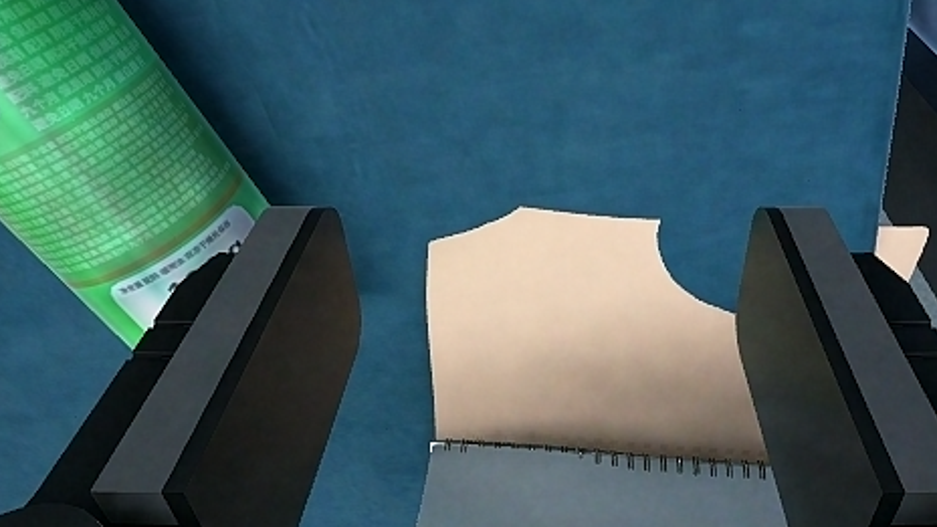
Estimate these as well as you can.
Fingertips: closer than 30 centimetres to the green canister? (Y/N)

Y

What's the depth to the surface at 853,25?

23.7 centimetres

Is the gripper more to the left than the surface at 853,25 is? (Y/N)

Y

